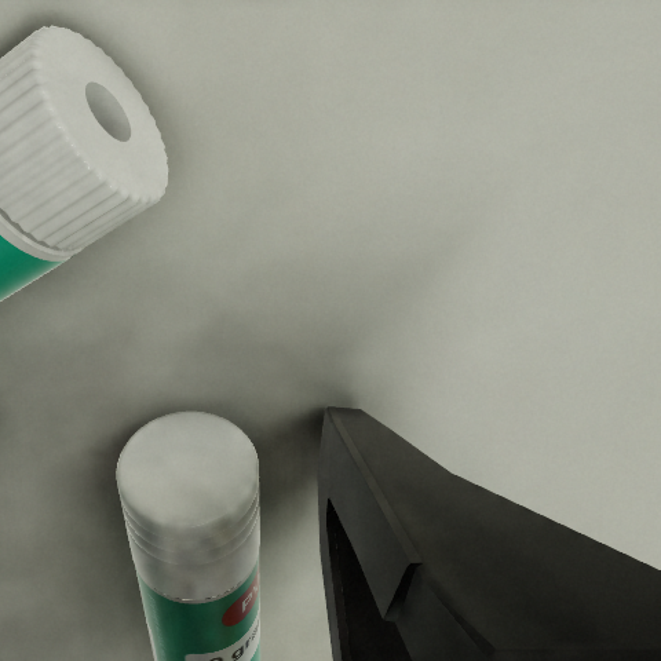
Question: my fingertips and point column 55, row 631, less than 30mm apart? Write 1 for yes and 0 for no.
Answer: 0

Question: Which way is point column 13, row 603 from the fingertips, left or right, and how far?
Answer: left 29mm

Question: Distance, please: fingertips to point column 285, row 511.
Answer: ~31mm

